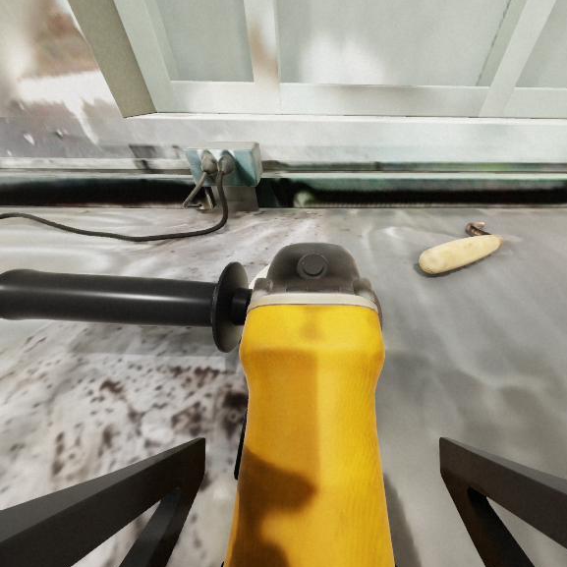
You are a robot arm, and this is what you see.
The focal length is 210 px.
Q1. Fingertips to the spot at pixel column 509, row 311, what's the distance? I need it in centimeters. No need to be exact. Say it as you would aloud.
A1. twenty-four centimetres

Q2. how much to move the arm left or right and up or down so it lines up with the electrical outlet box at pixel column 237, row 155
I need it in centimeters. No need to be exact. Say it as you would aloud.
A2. eleven centimetres left; twenty-six centimetres up

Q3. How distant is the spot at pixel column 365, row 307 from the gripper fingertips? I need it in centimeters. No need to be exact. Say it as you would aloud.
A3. six centimetres

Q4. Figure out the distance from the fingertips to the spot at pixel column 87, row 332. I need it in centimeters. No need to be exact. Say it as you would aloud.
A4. twenty-four centimetres

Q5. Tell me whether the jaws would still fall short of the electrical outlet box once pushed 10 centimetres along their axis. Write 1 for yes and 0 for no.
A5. 1

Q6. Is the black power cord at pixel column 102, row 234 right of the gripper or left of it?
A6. left

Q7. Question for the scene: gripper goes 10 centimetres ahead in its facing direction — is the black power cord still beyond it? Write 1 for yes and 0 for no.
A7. 1

